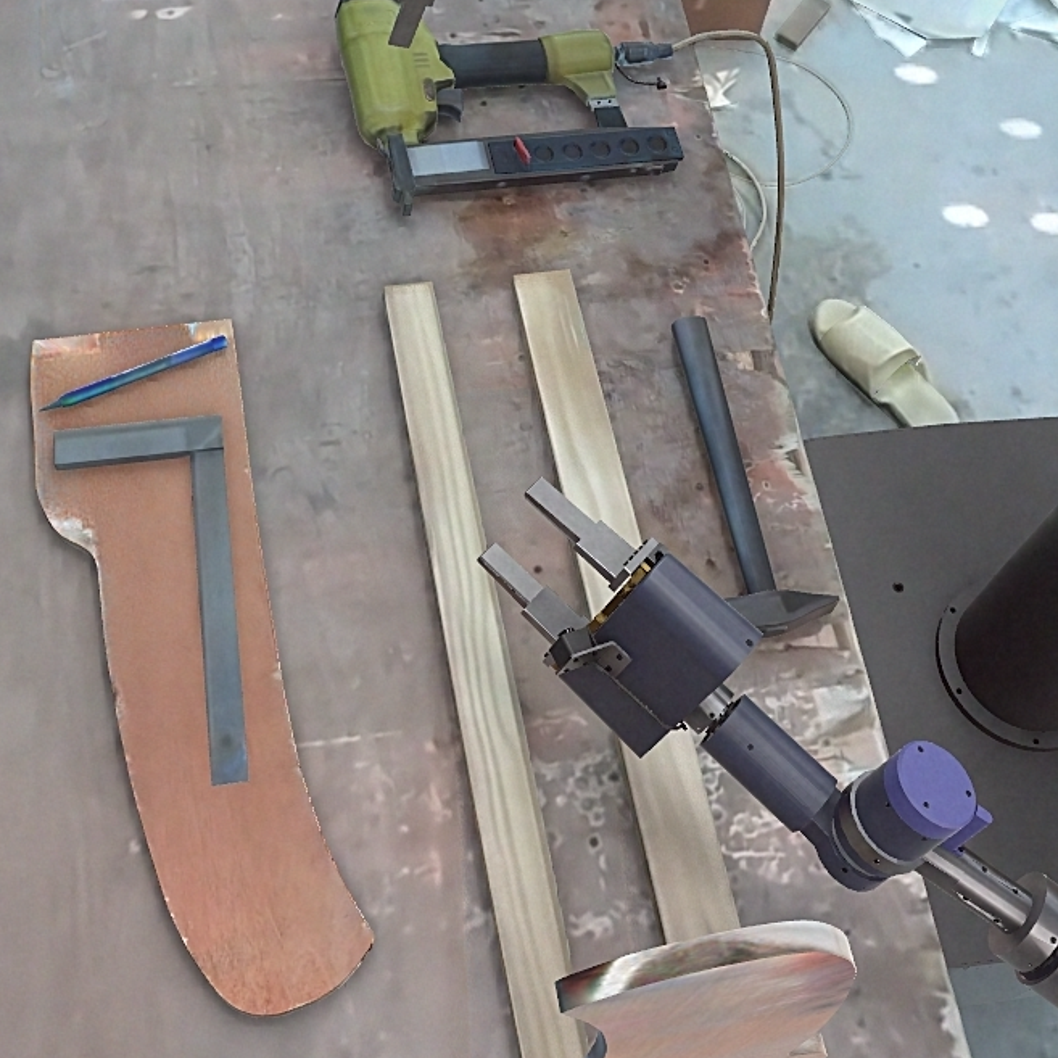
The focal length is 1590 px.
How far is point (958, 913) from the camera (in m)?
1.538
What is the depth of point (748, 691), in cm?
126.2
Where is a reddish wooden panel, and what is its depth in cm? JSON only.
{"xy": [279, 913], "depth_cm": 111.8}
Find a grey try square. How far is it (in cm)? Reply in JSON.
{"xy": [210, 493], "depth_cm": 128.0}
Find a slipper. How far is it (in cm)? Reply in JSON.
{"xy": [873, 359], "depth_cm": 230.3}
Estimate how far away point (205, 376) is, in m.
1.346
